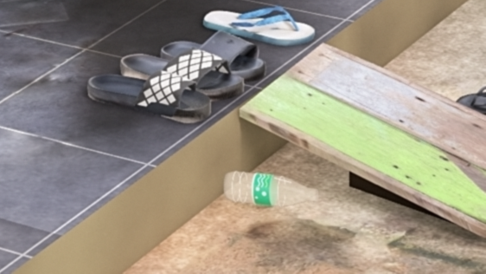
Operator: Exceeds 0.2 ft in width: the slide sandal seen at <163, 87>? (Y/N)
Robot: Y.
